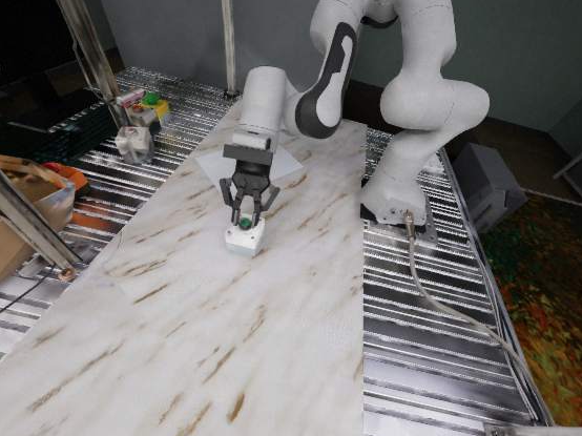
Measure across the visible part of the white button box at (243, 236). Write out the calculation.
Actual size ~ 9.2 cm
Endpoints: (239, 252), (249, 214)
Apparent size = sqrt((249 - 239)**2 + (252 - 214)**2) = 39 px
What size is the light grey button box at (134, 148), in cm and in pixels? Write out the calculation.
Actual size ~ 10.4 cm
Endpoints: (134, 127), (134, 162)
Apparent size = 162 - 127 = 35 px
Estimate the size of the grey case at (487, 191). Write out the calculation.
Actual size ~ 32.2 cm
Endpoints: (461, 151), (504, 218)
Apparent size = sqrt((504 - 461)**2 + (218 - 151)**2) = 80 px
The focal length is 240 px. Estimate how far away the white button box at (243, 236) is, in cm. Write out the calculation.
Depth = focal length * actual size / apparent size = 240 * 9.2 / 39 = 56.6 cm
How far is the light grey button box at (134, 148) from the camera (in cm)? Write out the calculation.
Depth = focal length * actual size / apparent size = 240 * 10.4 / 35 = 71.3 cm
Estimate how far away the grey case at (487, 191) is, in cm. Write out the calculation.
Depth = focal length * actual size / apparent size = 240 * 32.2 / 80 = 96.6 cm
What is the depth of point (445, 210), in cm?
86.6
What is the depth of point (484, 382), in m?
0.520
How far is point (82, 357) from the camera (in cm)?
41.4
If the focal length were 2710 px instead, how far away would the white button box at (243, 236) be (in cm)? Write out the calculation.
Depth = focal length * actual size / apparent size = 2710 * 9.2 / 39 = 639.3 cm
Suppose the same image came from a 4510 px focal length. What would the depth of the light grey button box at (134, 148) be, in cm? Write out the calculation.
Depth = focal length * actual size / apparent size = 4510 * 10.4 / 35 = 1340.1 cm
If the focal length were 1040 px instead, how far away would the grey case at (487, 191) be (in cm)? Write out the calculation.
Depth = focal length * actual size / apparent size = 1040 * 32.2 / 80 = 418.6 cm
